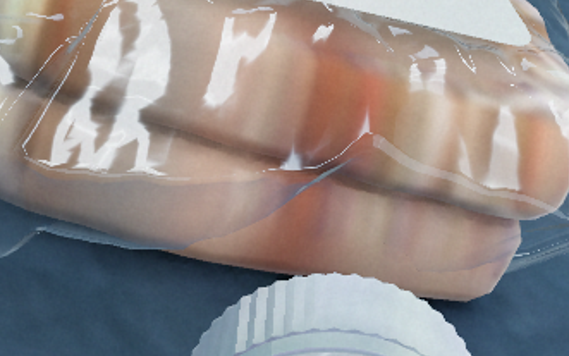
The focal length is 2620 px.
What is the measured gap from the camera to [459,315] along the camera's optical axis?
394 millimetres

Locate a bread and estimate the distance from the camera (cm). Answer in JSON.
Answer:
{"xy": [425, 95], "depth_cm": 36.5}

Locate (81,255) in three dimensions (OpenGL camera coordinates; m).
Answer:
(-0.028, -0.011, -0.364)

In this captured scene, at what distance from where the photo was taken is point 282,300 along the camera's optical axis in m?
0.294

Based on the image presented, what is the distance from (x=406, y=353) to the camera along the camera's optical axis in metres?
0.286

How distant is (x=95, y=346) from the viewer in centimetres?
34.7

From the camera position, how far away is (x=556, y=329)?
403 millimetres

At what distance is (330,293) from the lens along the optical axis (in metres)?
0.294

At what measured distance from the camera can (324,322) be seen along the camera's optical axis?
0.288 metres

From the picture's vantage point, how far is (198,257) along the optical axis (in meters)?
0.373

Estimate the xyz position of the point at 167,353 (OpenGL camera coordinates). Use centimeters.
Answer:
(-1.6, -2.4, -35.3)
